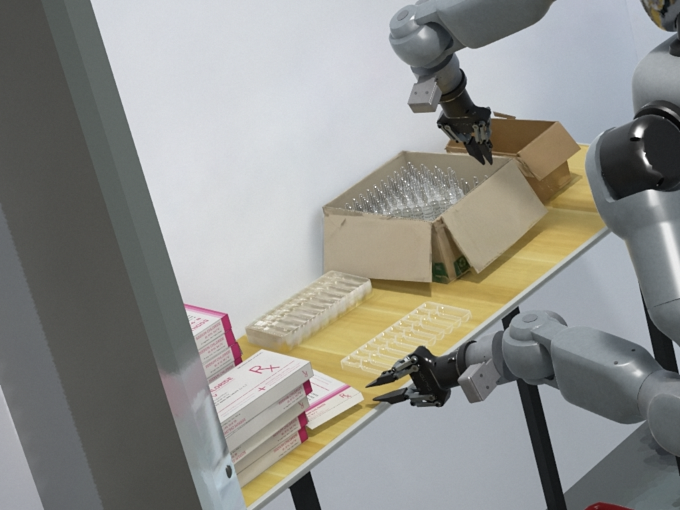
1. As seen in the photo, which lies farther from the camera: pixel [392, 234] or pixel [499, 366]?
Pixel [392, 234]
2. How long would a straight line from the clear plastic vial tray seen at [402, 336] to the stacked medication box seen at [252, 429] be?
About 0.40 m
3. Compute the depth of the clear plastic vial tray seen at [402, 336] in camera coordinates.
About 3.54 m
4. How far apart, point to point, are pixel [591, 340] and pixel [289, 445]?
About 0.51 m
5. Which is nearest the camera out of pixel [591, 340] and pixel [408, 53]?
Pixel [591, 340]
